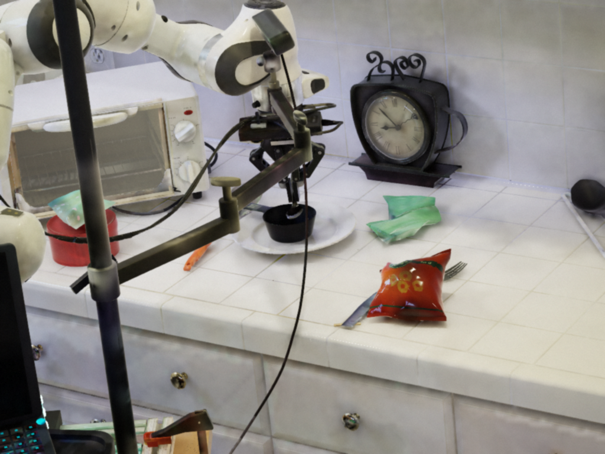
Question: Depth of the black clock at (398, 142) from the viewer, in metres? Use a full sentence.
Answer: The black clock at (398, 142) is at a depth of 3.46 meters.

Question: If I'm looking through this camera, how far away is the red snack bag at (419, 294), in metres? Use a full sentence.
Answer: Measured from the camera, the red snack bag at (419, 294) is 2.97 meters away.

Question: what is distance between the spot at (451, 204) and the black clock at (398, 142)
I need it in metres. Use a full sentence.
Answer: The Euclidean distance from the spot at (451, 204) to the black clock at (398, 142) measures 0.16 meters.

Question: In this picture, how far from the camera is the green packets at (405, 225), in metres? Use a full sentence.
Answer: By my estimate, the green packets at (405, 225) are 3.28 meters from the camera.

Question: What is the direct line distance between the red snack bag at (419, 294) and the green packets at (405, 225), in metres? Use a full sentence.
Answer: The red snack bag at (419, 294) and the green packets at (405, 225) are 0.33 meters apart.

